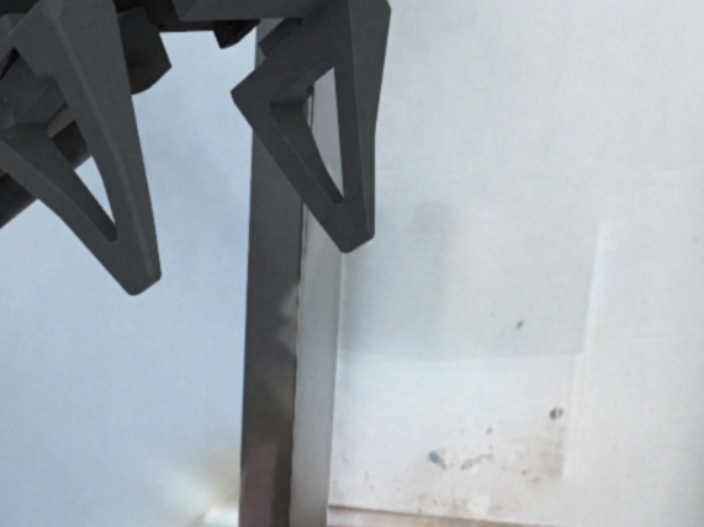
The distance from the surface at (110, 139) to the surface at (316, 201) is 9.7cm.
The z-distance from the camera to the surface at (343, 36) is 41.6cm.
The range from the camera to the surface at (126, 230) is 36.0cm.
